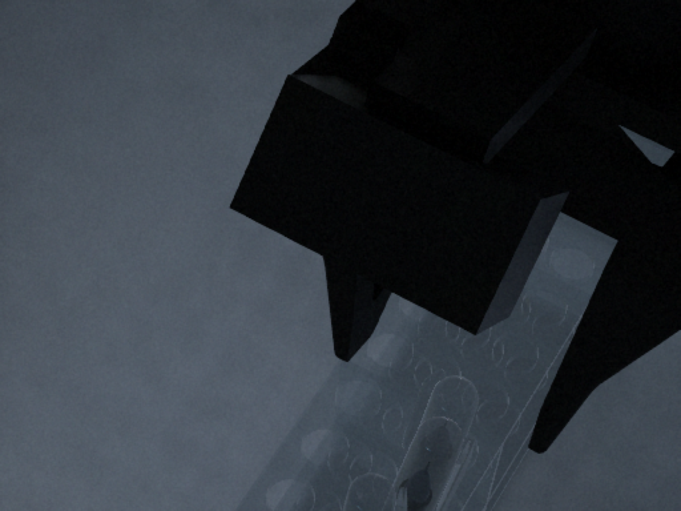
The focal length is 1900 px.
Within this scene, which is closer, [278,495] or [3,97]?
[278,495]

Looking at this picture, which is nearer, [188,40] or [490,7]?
[490,7]

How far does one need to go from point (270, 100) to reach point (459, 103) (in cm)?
35.4

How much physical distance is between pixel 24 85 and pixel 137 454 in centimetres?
14.4

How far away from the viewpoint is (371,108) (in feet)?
0.930

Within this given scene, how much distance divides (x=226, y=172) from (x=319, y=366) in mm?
78

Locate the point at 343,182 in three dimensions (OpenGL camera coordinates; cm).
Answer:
(0.0, 1.1, -28.0)

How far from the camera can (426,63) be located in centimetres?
29.0

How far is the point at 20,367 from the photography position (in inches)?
22.48

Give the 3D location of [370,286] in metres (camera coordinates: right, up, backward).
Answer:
(0.006, -0.007, -0.401)

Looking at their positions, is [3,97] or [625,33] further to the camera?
[3,97]

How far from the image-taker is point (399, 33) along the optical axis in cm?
37.2

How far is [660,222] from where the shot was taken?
0.339m

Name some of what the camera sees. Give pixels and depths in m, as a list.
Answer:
- pen (420,481): 0.413 m

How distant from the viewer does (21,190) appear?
1.991 feet

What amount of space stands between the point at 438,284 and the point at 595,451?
11.85 inches

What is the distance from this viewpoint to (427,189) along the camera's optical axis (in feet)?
0.905

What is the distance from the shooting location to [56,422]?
1.842ft
